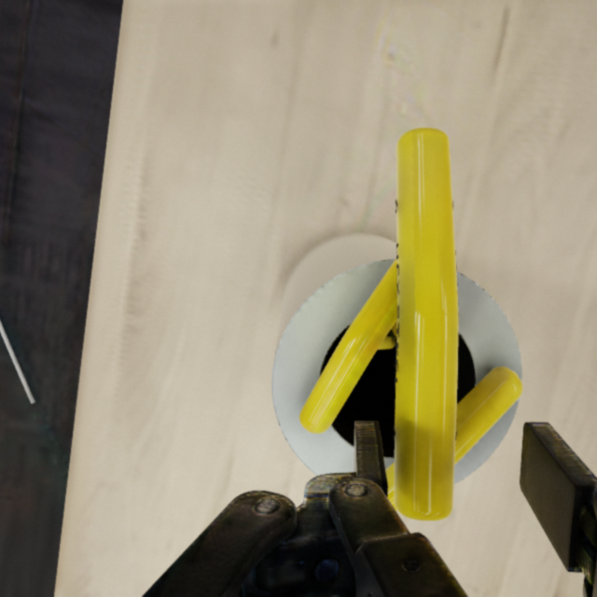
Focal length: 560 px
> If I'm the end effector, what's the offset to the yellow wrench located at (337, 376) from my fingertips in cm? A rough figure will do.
left by 3, up by 1, forward by 4
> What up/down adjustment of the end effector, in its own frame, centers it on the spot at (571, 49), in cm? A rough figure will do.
up by 16
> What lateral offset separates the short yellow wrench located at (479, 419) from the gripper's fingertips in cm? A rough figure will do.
right by 2
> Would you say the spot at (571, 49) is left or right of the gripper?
right
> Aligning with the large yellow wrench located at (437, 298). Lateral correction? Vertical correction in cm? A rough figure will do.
left by 0, up by 4
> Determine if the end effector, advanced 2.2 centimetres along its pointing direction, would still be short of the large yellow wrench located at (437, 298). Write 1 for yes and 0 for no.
0
